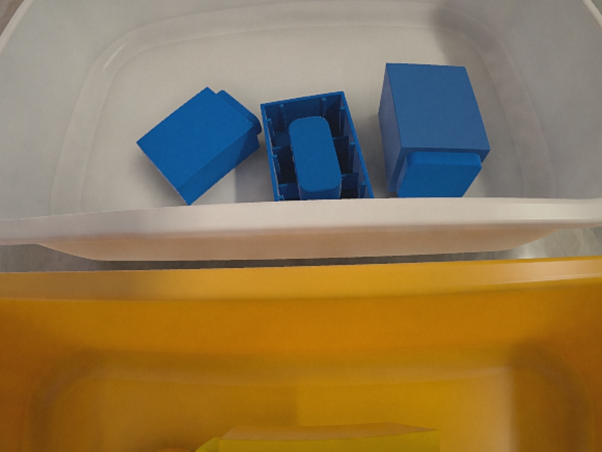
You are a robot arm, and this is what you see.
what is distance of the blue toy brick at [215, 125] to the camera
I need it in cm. roughly 14.7 centimeters
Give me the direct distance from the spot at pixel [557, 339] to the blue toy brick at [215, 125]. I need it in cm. roughly 14.8 centimeters
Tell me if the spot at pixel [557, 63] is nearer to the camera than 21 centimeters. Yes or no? yes
